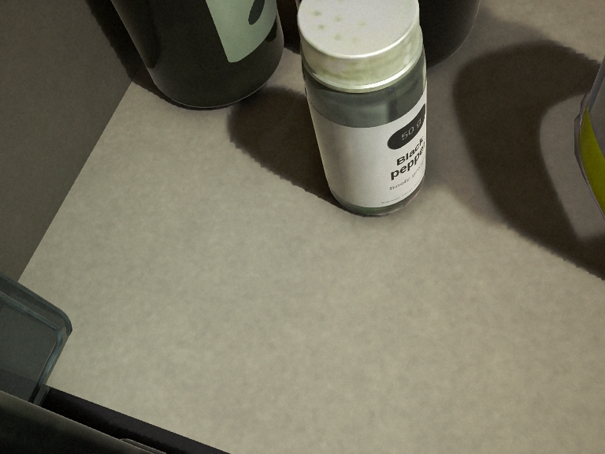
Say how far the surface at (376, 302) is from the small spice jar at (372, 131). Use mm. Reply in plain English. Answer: Around 78 mm, point to point.
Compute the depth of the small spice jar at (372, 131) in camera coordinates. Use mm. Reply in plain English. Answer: The small spice jar at (372, 131) sits about 231 mm away.
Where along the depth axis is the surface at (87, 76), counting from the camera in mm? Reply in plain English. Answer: Depth: 314 mm.
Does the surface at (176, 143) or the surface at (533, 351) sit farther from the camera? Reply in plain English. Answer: It's the surface at (176, 143).
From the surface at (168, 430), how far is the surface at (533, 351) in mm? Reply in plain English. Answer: Estimated: 150 mm.
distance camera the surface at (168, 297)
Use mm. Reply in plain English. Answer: I'd say 287 mm.
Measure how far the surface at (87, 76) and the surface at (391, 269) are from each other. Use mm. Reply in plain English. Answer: Approximately 175 mm.
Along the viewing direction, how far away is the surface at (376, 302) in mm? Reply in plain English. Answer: Around 271 mm.
